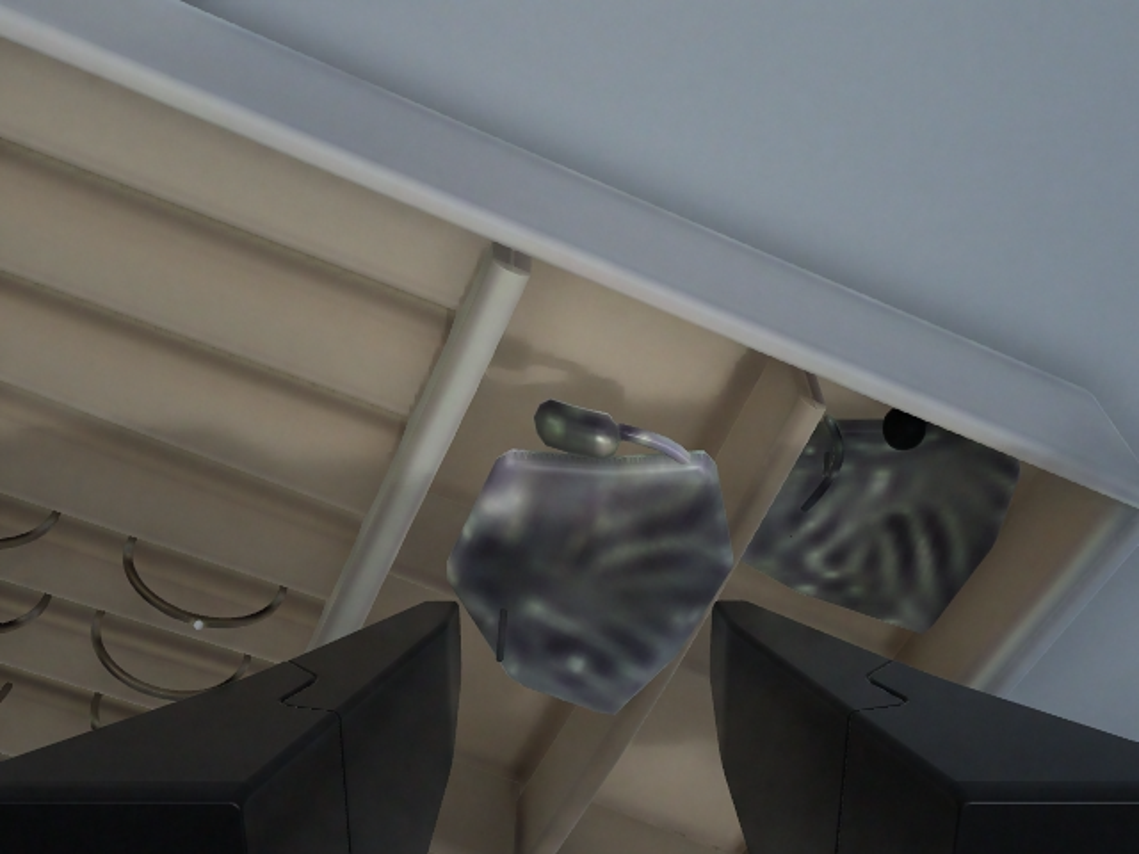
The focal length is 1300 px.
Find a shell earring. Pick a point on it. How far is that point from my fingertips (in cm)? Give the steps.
Where the fingertips would meet: pixel (598, 628), depth ≈ 15.6 cm
Shell earring: pixel (575, 609), depth ≈ 15.2 cm
Ahead = object depth − fingertip depth = 15.2 − 15.6 = -0.4 cm
Right of the fingertips ≈ -0.3 cm
Down from the fingertips ≈ -0.3 cm
Distance = √(ahead² + right² + down²) = √((-0.4)² + (-0.3)² + (-0.3)²) = 0.6 cm
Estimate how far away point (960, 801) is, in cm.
8.1
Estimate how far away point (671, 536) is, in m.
0.146
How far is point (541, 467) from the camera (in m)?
0.141
